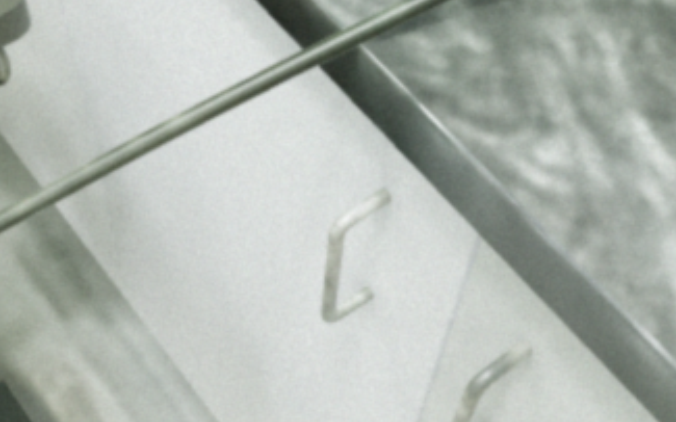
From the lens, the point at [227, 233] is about 80.3 cm away.
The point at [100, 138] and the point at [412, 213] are 49.4 cm apart.
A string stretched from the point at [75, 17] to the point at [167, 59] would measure 15.7 cm.
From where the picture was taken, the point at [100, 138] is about 96.5 cm away.
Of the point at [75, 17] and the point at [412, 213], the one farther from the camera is the point at [75, 17].
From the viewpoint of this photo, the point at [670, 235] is 43.2 cm away.
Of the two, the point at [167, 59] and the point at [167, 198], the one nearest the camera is the point at [167, 59].
